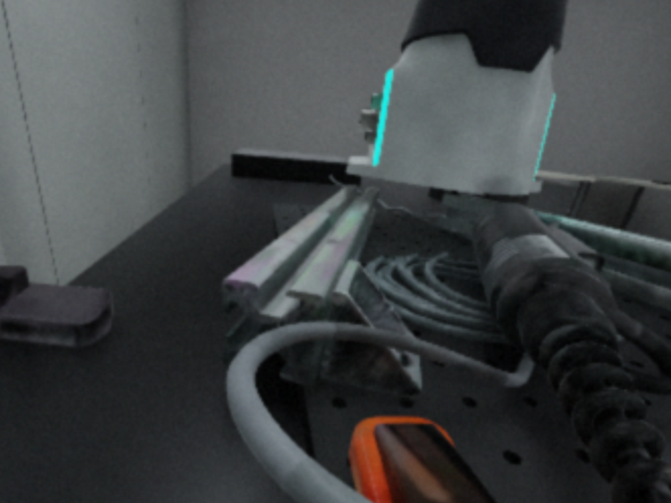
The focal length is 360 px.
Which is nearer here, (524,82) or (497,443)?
(497,443)

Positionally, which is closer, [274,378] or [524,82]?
[274,378]

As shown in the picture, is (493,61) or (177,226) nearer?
(493,61)

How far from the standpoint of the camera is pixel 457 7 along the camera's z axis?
0.28 m

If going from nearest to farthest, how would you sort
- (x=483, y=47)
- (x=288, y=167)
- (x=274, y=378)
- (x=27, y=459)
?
(x=27, y=459)
(x=274, y=378)
(x=483, y=47)
(x=288, y=167)

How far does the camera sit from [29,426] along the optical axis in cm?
10.6

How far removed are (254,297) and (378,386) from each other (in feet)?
0.19

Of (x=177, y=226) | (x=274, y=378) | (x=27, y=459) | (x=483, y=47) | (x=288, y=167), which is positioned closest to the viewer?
(x=27, y=459)

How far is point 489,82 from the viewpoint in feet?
0.93

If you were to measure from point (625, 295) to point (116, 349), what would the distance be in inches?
13.34

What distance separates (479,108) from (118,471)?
306mm

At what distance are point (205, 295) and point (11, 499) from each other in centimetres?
14.4

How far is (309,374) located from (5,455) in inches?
3.97

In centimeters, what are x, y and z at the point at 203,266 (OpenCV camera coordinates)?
(-10.5, 1.5, 26.9)

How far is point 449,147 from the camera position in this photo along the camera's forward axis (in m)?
0.29

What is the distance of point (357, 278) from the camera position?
0.16 m

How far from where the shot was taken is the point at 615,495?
0.223ft

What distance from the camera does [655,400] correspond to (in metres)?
0.15

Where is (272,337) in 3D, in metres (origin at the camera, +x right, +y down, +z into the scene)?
(-0.015, 0.021, 0.080)

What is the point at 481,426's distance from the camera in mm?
123

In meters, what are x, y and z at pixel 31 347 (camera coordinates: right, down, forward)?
(-0.141, 0.045, 0.146)

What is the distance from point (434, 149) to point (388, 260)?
97 mm

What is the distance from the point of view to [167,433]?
4.46 inches
